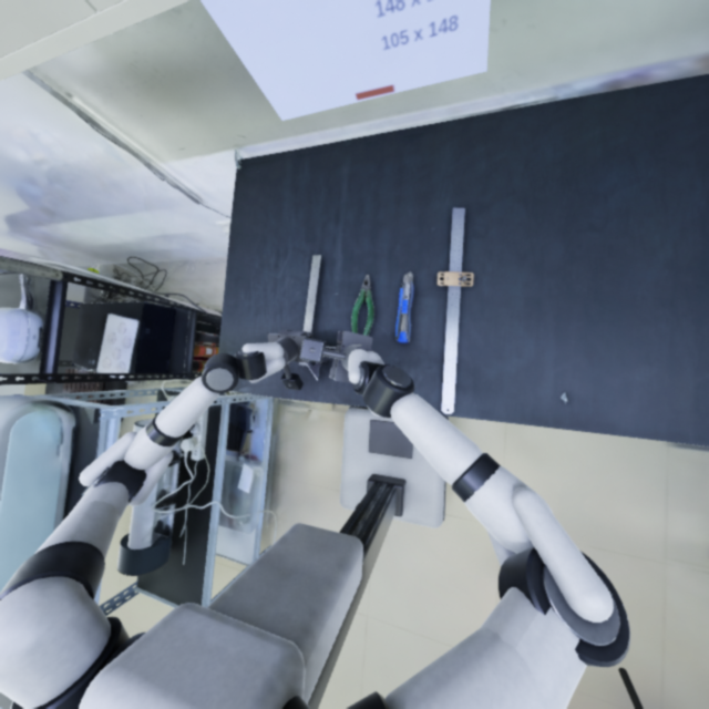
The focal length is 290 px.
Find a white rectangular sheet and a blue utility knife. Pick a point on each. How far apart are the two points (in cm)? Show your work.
White rectangular sheet: pixel (116, 340), depth ≈ 139.5 cm
Blue utility knife: pixel (402, 329), depth ≈ 69.3 cm
Gap across the image ≈ 126.5 cm
Depth gap = 139.5 - 69.3 = 70.2 cm
Total distance = √(gap across the image² + depth gap²) = √(126.5² + 70.2²) = 144.7 cm
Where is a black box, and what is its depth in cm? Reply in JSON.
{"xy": [153, 356], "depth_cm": 143.4}
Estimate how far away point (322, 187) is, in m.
0.80
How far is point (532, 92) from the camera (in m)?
0.65
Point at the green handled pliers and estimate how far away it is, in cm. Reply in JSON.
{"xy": [368, 327], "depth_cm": 71.3}
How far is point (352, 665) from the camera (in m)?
1.47
